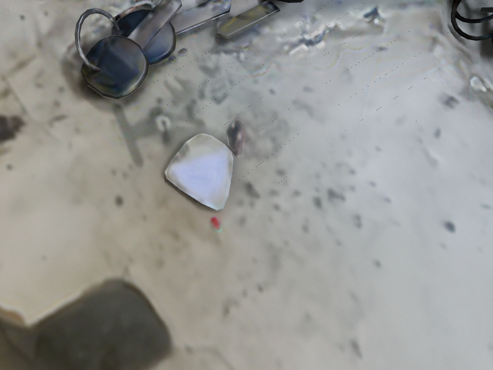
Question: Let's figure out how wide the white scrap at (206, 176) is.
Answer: Approx. 2.3 centimetres

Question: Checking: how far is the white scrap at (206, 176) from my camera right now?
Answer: Approx. 15.5 centimetres

